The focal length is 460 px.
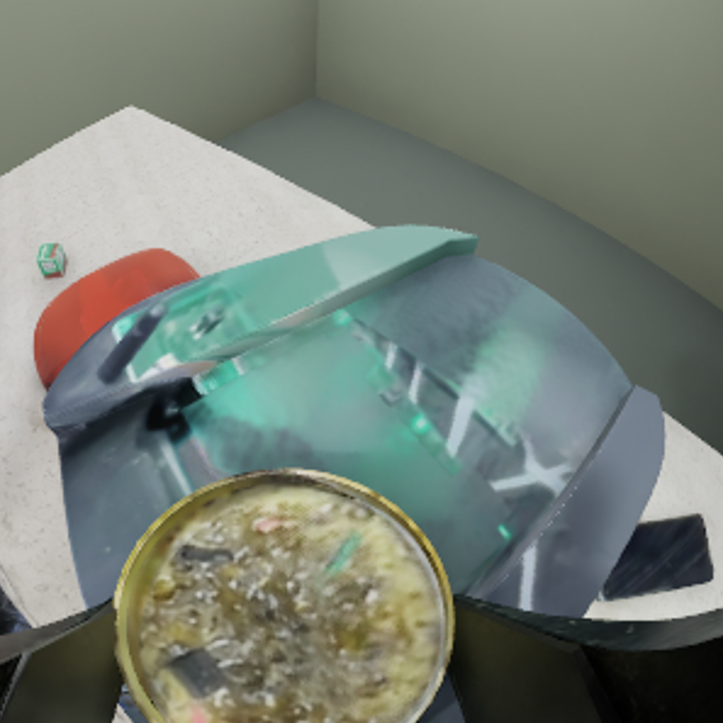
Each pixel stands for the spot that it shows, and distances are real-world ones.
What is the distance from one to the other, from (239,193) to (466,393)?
1.834 ft

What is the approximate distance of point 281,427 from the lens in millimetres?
185

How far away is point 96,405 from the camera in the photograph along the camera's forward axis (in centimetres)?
16.5

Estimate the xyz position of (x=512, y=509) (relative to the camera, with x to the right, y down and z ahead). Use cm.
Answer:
(6.3, 6.1, 17.8)

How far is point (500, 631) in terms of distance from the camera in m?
0.080

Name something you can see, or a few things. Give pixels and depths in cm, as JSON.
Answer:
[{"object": "round shallow tin", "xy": [266, 597], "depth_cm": 10.1}]

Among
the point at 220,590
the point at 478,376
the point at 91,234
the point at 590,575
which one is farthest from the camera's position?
the point at 91,234

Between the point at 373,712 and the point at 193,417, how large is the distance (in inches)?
5.24

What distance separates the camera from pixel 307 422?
188mm

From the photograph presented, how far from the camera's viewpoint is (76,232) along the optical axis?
0.554 m

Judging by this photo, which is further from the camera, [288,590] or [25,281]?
[25,281]

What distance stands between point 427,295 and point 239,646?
186 millimetres

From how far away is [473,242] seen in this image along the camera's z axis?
0.252 metres

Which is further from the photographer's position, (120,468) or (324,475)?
(120,468)

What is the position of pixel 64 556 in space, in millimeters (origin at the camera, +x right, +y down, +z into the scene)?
(-251, 189, 331)

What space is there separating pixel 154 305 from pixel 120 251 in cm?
43.4

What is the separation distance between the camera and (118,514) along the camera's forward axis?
15.2 centimetres

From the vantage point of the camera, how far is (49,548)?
33.1 cm
